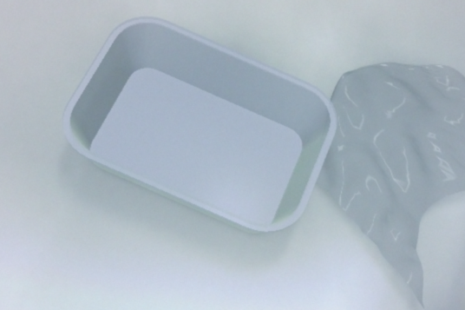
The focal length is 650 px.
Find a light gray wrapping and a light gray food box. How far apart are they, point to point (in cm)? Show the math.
Light gray wrapping: pixel (440, 138), depth ≈ 49.8 cm
Light gray food box: pixel (219, 111), depth ≈ 48.8 cm
Offset in the image plane ≈ 17.0 cm
Depth offset = 49.8 − 48.8 = 1.0 cm
Straight-line distance = √(offset in the image plane² + depth offset²) = √(17.0² + 1.0²) = 17.0 cm
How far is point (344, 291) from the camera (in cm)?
45.6
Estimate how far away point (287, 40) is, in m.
0.527
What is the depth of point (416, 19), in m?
0.557
